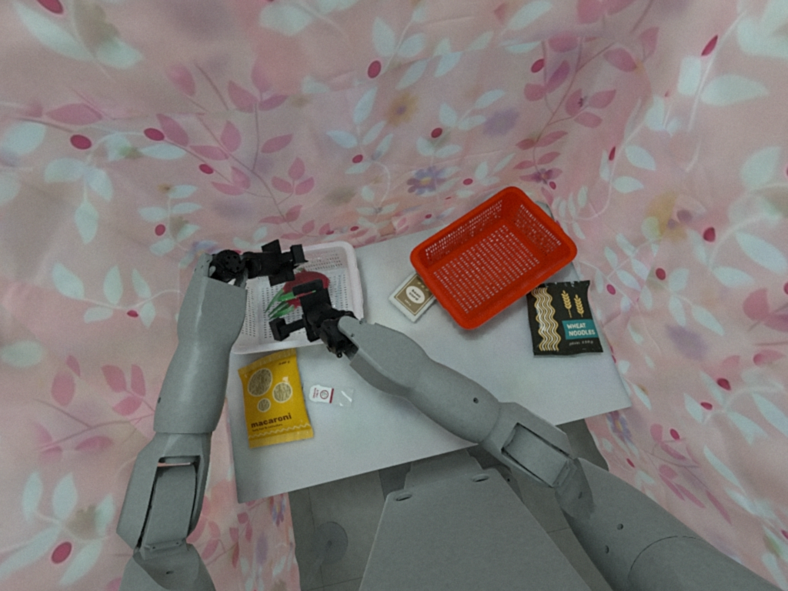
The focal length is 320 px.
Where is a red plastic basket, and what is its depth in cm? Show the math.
Location: (508, 293)
Edge pixels: (434, 296), (549, 215)
Span in pixels = sqrt((549 - 434)^2 + (296 - 215)^2) = 141 px
Physical span: about 36.8 cm
Distance = focal length * physical span / span in pixels = 320 * 36.8 / 141 = 83.5 cm
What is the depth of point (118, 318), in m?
0.571
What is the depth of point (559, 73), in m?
0.577
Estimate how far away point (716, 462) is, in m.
0.598
